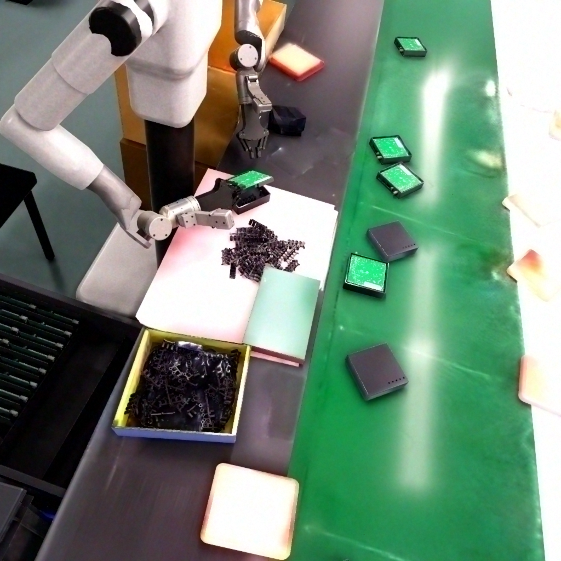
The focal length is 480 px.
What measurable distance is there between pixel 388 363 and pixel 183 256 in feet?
1.85

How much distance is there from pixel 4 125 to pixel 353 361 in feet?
2.87

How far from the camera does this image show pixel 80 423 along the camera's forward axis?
1.19m

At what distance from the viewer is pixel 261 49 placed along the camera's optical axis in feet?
4.22

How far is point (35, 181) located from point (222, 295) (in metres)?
0.98

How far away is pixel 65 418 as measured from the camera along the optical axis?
121.3 centimetres

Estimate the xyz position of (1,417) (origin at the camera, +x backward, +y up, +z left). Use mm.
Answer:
(-1109, -315, 643)

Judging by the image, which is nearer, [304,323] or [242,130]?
[304,323]

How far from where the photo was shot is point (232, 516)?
864 millimetres

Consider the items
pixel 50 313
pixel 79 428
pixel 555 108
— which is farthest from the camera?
pixel 555 108

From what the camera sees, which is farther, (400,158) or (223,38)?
(223,38)

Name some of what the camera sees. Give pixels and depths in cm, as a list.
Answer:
- black stool (10, 179): 163.8 cm
- green circuit board (253, 176): 131.4 cm
- green slab (291, 322): 111.3 cm
- rounded square slab (251, 515): 87.0 cm
- dark grey housing (381, 359): 114.3 cm

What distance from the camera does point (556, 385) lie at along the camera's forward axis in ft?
3.88

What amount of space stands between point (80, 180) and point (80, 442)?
639mm

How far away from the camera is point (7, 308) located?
129.9cm

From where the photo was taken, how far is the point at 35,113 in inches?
35.44

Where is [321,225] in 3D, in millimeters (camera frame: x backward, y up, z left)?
(-1342, 153, -115)

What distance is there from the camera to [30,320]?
1.29 m
